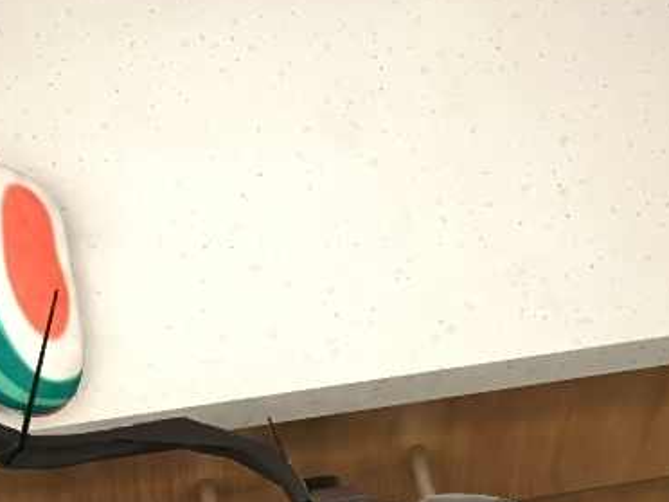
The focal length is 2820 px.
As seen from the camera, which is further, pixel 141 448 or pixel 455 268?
pixel 455 268

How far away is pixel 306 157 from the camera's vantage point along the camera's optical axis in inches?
49.26

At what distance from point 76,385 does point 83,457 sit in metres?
0.204

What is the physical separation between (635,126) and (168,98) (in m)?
0.210

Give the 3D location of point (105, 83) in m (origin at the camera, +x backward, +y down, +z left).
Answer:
(-1.269, -0.075, 0.103)

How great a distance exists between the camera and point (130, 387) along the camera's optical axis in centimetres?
119.0

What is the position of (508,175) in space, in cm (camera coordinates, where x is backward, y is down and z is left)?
(-124.8, -3.3, -7.7)

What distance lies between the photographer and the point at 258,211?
1.236 m

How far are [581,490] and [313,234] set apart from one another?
0.761ft

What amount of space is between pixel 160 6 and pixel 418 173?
0.482 ft

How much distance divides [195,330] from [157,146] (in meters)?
0.095

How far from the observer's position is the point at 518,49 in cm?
128.3

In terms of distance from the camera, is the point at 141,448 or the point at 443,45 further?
the point at 443,45

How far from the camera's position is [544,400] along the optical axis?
128.4cm

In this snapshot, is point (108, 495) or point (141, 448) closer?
point (141, 448)

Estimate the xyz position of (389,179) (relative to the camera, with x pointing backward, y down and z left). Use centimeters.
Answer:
(-124.6, -3.2, -2.4)

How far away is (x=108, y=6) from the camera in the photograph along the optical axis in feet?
4.237

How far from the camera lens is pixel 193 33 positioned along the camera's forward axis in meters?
1.285

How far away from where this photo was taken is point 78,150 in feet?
4.104

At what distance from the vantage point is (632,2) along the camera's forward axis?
129.8 centimetres

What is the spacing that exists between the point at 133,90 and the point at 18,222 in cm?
10.9
